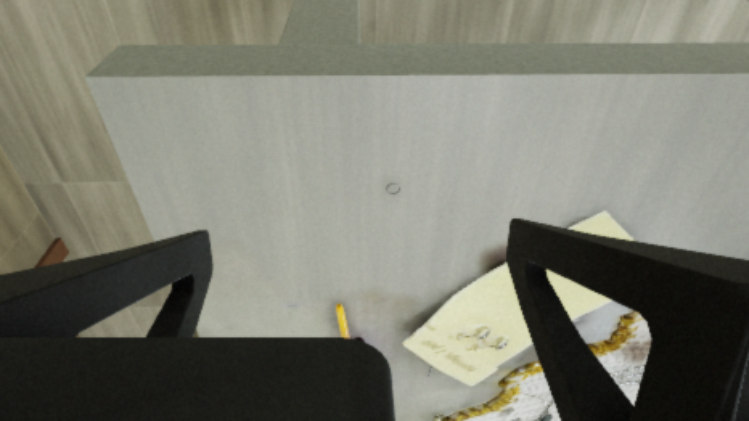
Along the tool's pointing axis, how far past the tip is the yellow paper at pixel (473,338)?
Around 166 mm

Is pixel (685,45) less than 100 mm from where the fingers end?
No

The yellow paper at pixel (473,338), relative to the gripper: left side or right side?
Right

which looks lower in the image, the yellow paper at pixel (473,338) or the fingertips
The yellow paper at pixel (473,338)

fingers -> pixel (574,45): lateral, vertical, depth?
Right: 122 mm / up: 44 mm / forward: 142 mm

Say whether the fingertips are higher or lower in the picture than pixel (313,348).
Higher

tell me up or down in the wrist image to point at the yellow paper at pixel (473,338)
Down

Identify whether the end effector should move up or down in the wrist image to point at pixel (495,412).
Down

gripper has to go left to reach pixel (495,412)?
No

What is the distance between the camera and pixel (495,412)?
Around 435 mm

